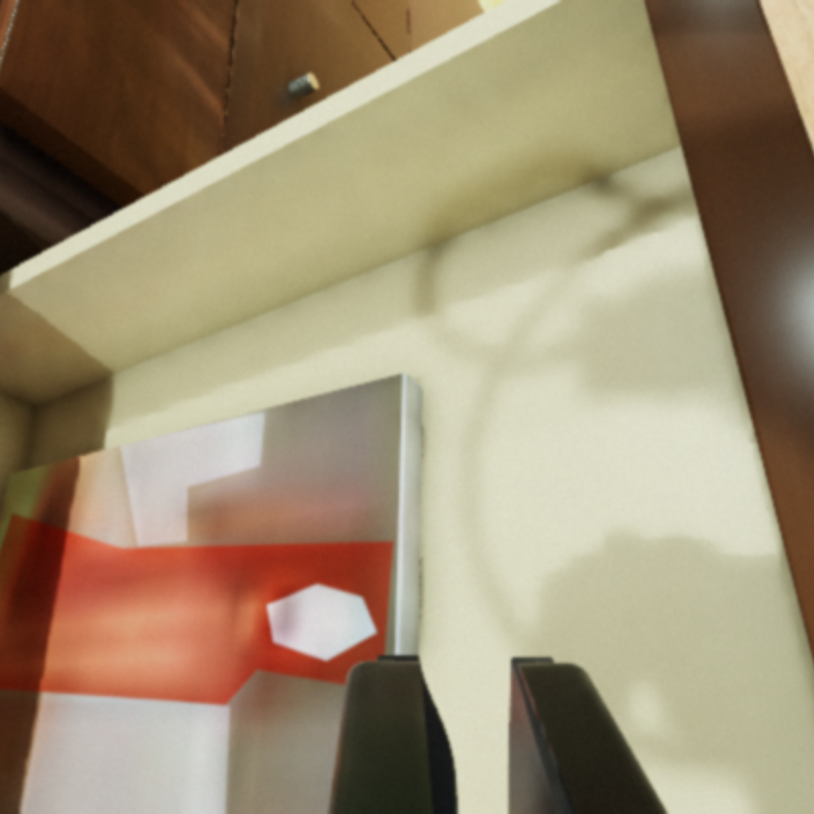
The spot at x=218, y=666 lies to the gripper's left.
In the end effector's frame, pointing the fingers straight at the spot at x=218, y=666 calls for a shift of 6 centimetres left and 7 centimetres down.
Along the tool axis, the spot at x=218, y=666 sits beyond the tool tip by 17 centimetres.
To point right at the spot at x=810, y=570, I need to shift 4 centimetres right and 1 centimetre up.
